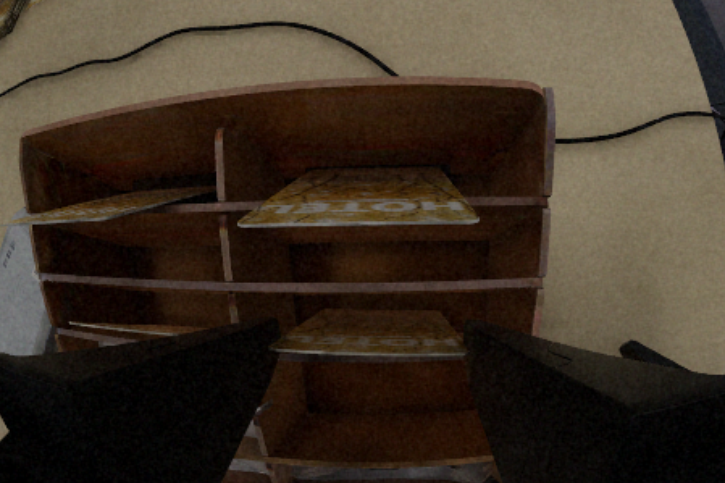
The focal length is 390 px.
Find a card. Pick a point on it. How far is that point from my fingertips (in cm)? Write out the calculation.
Where the fingertips would meet: at (374, 331), depth ~ 11.0 cm
Card: at (331, 330), depth ~ 12.7 cm
Forward = object depth - fingertip depth = 12.7 - 11.0 = 1.7 cm
Right of the fingertips ~ -1.5 cm
Down from the fingertips ~ 0.4 cm
Straight-line distance = sqrt(forward**2 + right**2 + down**2) = sqrt(1.7**2 + (-1.5)**2 + 0.4**2) = 2.3 cm
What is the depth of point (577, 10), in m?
0.26
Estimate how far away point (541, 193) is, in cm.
11.5
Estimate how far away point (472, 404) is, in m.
0.21
